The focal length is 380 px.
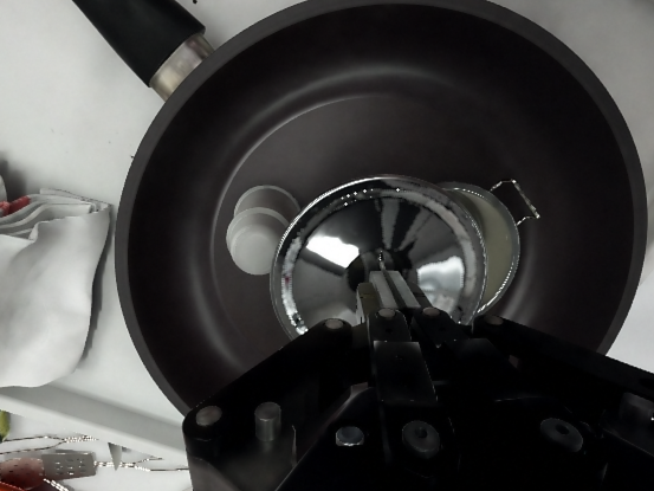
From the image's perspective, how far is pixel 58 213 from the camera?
246mm

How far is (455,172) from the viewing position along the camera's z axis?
262 millimetres

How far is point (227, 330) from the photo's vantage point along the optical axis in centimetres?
28.9

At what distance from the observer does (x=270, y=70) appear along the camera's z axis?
0.711ft

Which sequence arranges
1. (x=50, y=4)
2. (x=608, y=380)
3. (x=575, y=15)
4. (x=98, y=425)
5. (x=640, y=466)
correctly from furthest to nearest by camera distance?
(x=98, y=425), (x=575, y=15), (x=50, y=4), (x=608, y=380), (x=640, y=466)

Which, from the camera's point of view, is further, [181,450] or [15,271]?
[181,450]

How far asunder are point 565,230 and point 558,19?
0.433ft

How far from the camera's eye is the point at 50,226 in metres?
0.225

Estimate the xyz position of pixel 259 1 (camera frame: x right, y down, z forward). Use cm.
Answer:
(-4.1, -14.4, 22.6)

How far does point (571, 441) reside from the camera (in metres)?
0.068

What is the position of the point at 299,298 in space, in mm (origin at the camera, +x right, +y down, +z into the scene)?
(-13, 25, 177)

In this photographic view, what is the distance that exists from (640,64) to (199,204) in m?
0.298

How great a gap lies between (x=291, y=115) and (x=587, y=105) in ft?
0.540

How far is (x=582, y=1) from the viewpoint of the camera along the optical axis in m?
0.238

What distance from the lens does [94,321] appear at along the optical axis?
285 millimetres

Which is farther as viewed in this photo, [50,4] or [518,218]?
[518,218]

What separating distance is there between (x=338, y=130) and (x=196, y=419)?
0.205m

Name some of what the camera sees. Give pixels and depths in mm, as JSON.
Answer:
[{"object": "small slotted spatula", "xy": [88, 460], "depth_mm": 331}, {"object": "white cloth", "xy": [30, 259], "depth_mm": 228}]
